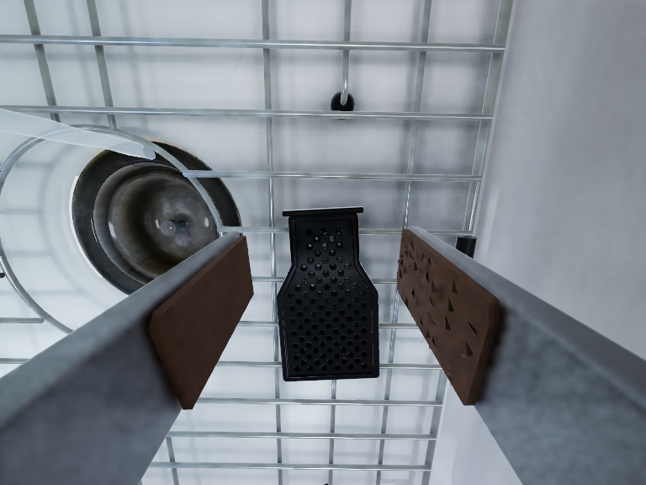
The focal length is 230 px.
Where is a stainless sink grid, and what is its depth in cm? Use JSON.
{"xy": [464, 244], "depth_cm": 12.1}
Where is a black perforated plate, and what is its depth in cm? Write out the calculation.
Location: (347, 347)
Endpoints: (276, 296), (377, 291)
Size in pixels = √((377 − 276)² + (296 − 291)²) = 101 px
Real size ≈ 5.1 cm
Depth = focal length × real size ÷ size in pixels = 230 × 5.1 ÷ 101 = 11.6 cm
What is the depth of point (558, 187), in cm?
11.1
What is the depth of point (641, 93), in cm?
8.2
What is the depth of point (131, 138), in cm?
11.1
